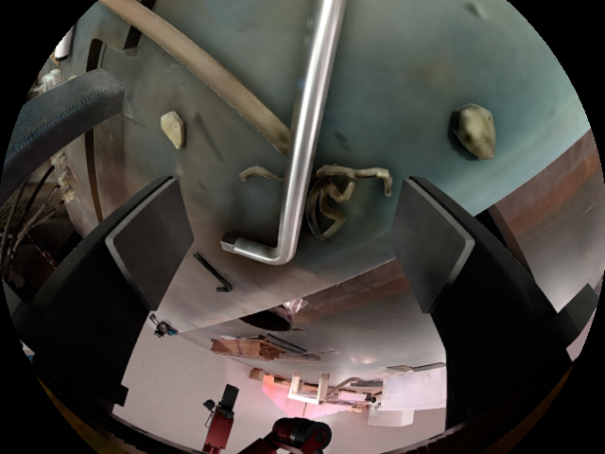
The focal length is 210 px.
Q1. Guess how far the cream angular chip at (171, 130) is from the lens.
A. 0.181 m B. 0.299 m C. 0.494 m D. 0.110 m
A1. D.

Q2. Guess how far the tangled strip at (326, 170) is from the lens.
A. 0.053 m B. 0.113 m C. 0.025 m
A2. B.

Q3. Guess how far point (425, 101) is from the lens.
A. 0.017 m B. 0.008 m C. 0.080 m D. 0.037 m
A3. C.

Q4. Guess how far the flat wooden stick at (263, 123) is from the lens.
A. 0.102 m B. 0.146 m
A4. A.

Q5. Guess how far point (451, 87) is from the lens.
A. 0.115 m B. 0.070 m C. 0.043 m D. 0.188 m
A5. B.

